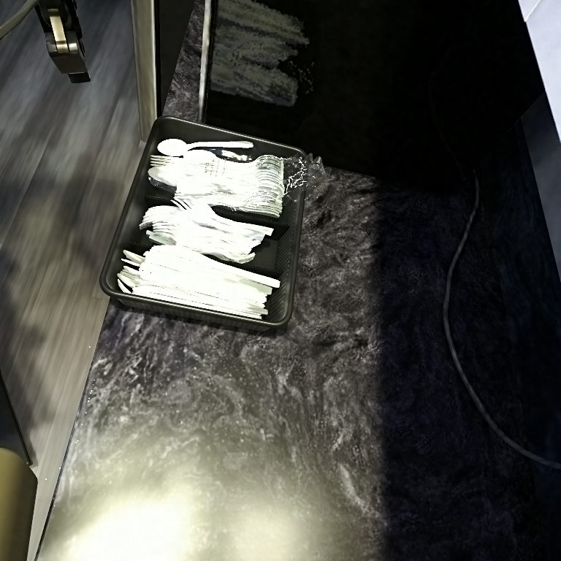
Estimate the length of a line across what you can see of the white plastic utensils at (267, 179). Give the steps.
Physical size ≈ 23.5 cm
Edges: (171, 164), (327, 189)
Apparent size = √((327 - 171)² + (189 - 164)²) = 158 px
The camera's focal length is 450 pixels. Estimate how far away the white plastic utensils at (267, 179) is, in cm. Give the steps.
Depth = focal length · physical size / apparent size = 450 · 23.5 / 158 = 66.9 cm
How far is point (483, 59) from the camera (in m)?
0.587
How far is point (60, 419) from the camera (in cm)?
123.5
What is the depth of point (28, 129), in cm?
163.4
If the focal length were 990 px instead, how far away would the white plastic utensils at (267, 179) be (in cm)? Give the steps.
Depth = focal length · physical size / apparent size = 990 · 23.5 / 158 = 147.2 cm
